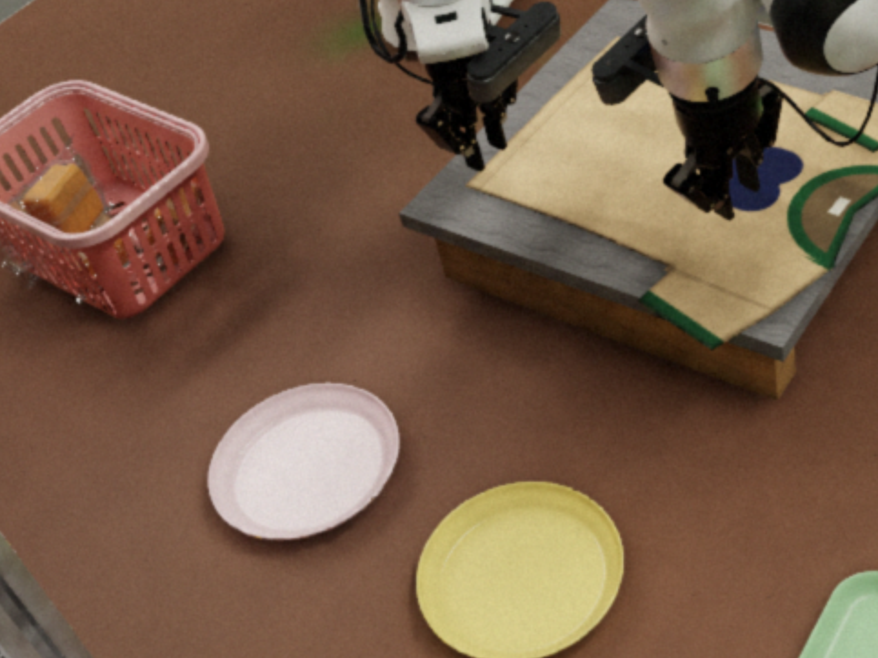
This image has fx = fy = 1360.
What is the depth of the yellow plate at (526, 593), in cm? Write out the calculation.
True span ≈ 18.7 cm
Opposite edges: (416, 572), (623, 572)
Apparent span = 623 - 416 = 207 px
Distance from the camera = focal length · true span / apparent span = 1360 · 18.7 / 207 = 122.9 cm
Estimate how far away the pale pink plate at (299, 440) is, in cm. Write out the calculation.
True span ≈ 19.0 cm
Opposite edges: (214, 506), (392, 417)
Apparent span = √((392 - 214)² + (506 - 417)²) = 199 px
Distance from the camera = focal length · true span / apparent span = 1360 · 19.0 / 199 = 129.8 cm
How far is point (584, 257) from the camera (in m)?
1.359
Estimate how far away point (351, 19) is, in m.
1.939
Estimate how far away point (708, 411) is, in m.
1.334
